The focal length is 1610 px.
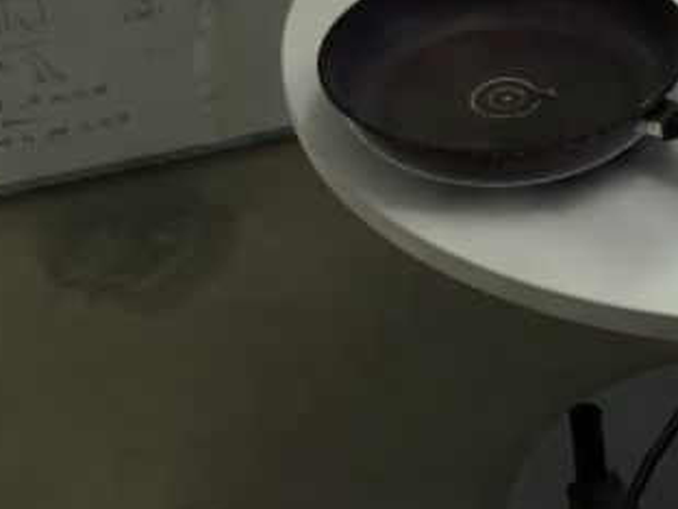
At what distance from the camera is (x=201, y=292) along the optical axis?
2.427m

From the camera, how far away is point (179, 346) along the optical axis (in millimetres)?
2336

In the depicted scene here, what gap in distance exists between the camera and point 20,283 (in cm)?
250.3

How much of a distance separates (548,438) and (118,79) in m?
0.960

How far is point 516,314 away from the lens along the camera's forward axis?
90.12 inches

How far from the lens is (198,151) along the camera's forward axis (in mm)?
2687

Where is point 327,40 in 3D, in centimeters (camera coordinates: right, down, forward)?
(-0.9, -18.1, 138.6)

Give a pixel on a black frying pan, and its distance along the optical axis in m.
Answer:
[589,46], 1.429 m

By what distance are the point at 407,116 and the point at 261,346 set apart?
97.9 cm

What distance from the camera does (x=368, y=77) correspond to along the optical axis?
1422mm

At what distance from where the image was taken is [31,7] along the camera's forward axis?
2509mm

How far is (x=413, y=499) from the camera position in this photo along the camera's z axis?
2036 millimetres

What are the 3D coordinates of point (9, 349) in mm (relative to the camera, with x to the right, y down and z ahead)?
(-471, 138, 2384)
